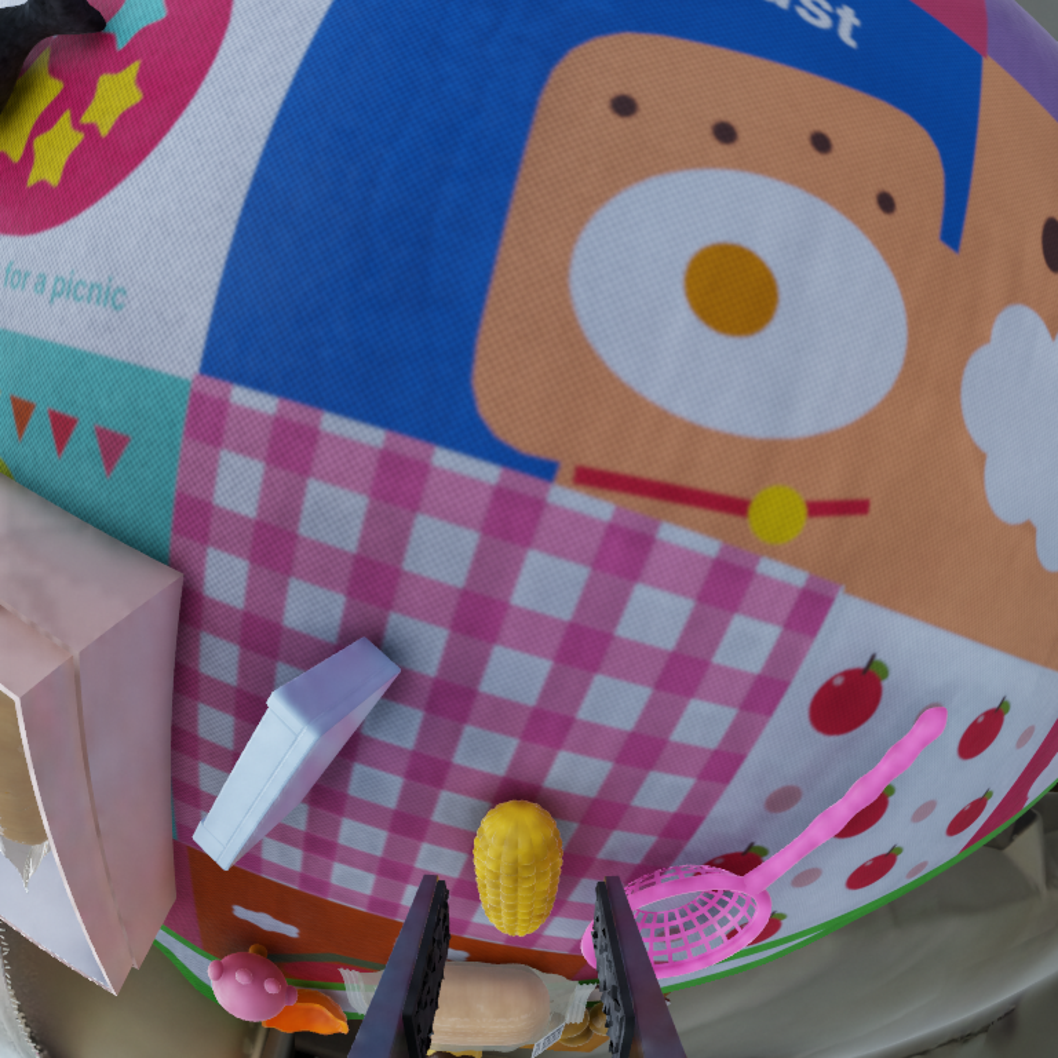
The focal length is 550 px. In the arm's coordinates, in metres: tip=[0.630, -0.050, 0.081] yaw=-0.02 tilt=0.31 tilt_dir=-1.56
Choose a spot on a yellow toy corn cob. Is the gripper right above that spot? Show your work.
Yellow toy corn cob: at (514, 835)
Going straight down, the gripper lands at: (521, 867)
Error right in the image ≈ -0.002 m
Error up in the image ≈ 0.009 m
Image right, in the arm's axes = (cos(yaw), sin(yaw)) = (cos(-0.02), sin(-0.02)) = (1.000, -0.020)
Image up, in the arm's axes = (-sin(yaw), cos(yaw)) = (0.020, 1.000)
Move = error right * image right + error up * image up = -0.002 * (1.000, -0.020) + 0.009 * (0.020, 1.000) = (-0.002, 0.009) m
New position = tip + move = (0.630, -0.050) + (-0.002, 0.009) = (0.628, -0.041) m
Distance to move = sqrt((-0.002)^2 + 0.009^2) = 0.009 m
Lined up (within 0.02 m)? 0.009 < 0.02, so yes
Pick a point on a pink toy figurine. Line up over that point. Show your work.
Pink toy figurine: at (243, 971)
Going straight down, the gripper lands at: (521, 867)
Error right in the image ≈ -0.128 m
Error up in the image ≈ -0.104 m
Image right, in the arm's axes = (cos(yaw), sin(yaw)) = (cos(-0.02), sin(-0.02)) = (1.000, -0.020)
Image up, in the arm's axes = (-sin(yaw), cos(yaw)) = (0.020, 1.000)
Move = error right * image right + error up * image up = -0.128 * (1.000, -0.020) + (-0.104) * (0.020, 1.000) = (-0.130, -0.101) m
New position = tip + move = (0.630, -0.050) + (-0.130, -0.101) = (0.500, -0.151) m
Distance to move = sqrt((-0.130)^2 + (-0.101)^2) = 0.165 m
Lined up before moving (within 0.02 m)? 0.165 >= 0.02, so no
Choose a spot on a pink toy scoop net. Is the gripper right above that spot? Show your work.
Pink toy scoop net: at (801, 846)
Going straight down, the gripper lands at: (521, 867)
Error right in the image ≈ 0.090 m
Error up in the image ≈ -0.003 m
Image right, in the arm's axes = (cos(yaw), sin(yaw)) = (cos(-0.02), sin(-0.02)) = (1.000, -0.020)
Image up, in the arm's axes = (-sin(yaw), cos(yaw)) = (0.020, 1.000)
Move = error right * image right + error up * image up = 0.090 * (1.000, -0.020) + (-0.003) * (0.020, 1.000) = (0.090, -0.005) m
New position = tip + move = (0.630, -0.050) + (0.090, -0.005) = (0.720, -0.055) m
Distance to move = sqrt(0.090^2 + (-0.005)^2) = 0.090 m
Lined up (within 0.02 m)? 0.090 >= 0.02, so no
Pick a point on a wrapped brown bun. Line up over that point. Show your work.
Wrapped brown bun: at (470, 1000)
Going straight down, the gripper lands at: (521, 867)
Error right in the image ≈ -0.023 m
Error up in the image ≈ -0.104 m
Image right, in the arm's axes = (cos(yaw), sin(yaw)) = (cos(-0.02), sin(-0.02)) = (1.000, -0.020)
Image up, in the arm's axes = (-sin(yaw), cos(yaw)) = (0.020, 1.000)
Move = error right * image right + error up * image up = -0.023 * (1.000, -0.020) + (-0.104) * (0.020, 1.000) = (-0.025, -0.104) m
New position = tip + move = (0.630, -0.050) + (-0.025, -0.104) = (0.605, -0.154) m
Distance to move = sqrt((-0.025)^2 + (-0.104)^2) = 0.107 m
Lined up before moving (within 0.02 m)? 0.107 >= 0.02, so no
